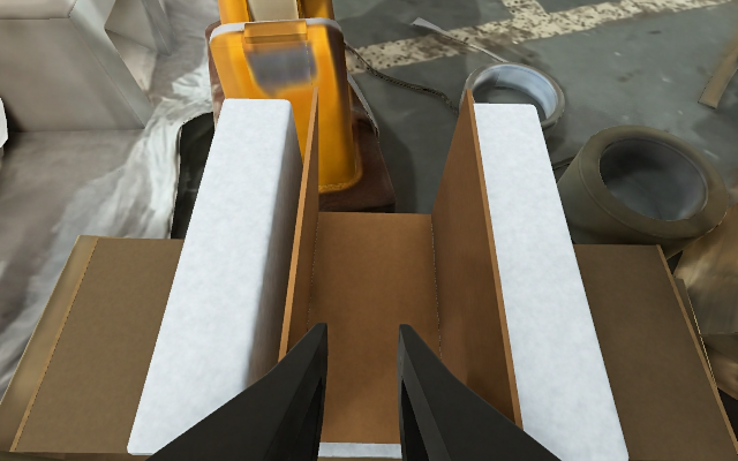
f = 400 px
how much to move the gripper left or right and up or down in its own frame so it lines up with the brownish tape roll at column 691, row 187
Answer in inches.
To center the brownish tape roll at column 691, row 187 on the tool axis, the gripper moves 9.5 inches to the right and 0.9 inches down.
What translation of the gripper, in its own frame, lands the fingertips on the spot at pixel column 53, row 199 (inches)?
The TCP reaches the spot at pixel column 53, row 199 after a tool-frame translation of 9.5 inches to the left, 1.3 inches down and 7.7 inches forward.
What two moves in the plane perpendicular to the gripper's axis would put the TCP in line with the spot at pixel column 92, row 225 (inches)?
In the gripper frame, pointing the fingers straight at the spot at pixel column 92, row 225 calls for a shift of 8.4 inches to the left and 2.0 inches down.
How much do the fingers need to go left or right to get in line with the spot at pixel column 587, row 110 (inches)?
8.4 inches to the right to line up with the spot at pixel column 587, row 110.
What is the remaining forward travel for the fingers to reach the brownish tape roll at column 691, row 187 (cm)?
It's 19.4 centimeters.
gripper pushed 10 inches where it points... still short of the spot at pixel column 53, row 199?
nope
